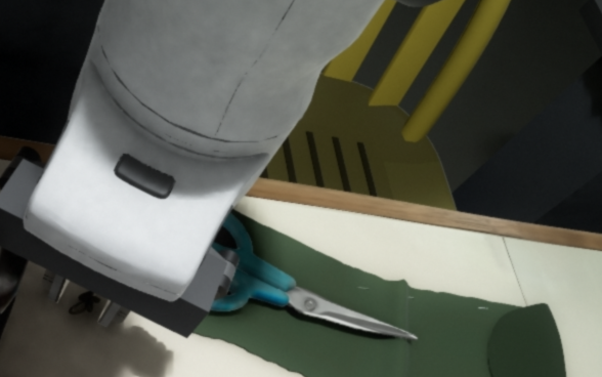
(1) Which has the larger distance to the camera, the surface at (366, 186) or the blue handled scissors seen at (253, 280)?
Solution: The surface at (366, 186)
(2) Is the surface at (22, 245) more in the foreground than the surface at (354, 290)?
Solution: Yes
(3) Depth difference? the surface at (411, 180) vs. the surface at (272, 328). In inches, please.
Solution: About 25.4 inches
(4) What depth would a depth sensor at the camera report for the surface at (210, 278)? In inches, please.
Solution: About 10.9 inches
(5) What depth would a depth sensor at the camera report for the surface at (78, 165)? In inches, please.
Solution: About 9.6 inches
